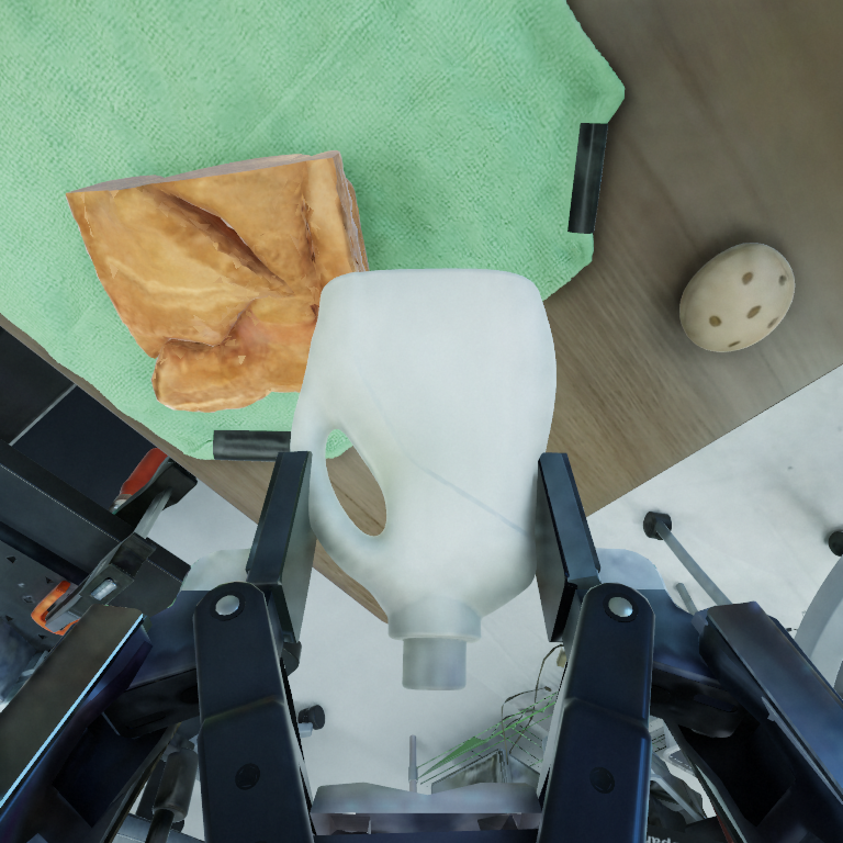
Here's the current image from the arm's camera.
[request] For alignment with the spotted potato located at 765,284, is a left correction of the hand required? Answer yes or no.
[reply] no
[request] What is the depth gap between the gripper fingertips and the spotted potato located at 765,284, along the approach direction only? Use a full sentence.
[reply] The fingertips would draw even with the spotted potato located at 765,284 after a forward move of 5.9 in.
